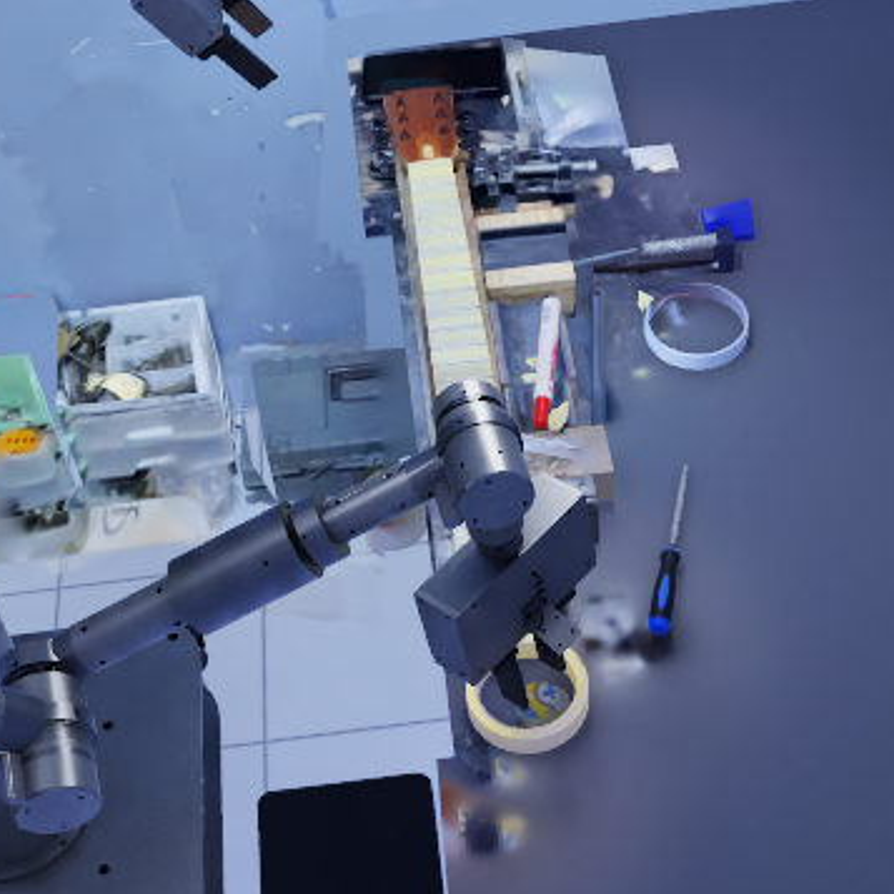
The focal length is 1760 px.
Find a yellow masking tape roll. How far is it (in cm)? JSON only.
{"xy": [499, 739], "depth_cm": 142.4}
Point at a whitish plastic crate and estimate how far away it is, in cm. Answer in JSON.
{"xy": [174, 406], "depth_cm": 249.6}
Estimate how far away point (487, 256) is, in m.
1.75
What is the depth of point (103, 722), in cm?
211.3
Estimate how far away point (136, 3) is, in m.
1.68
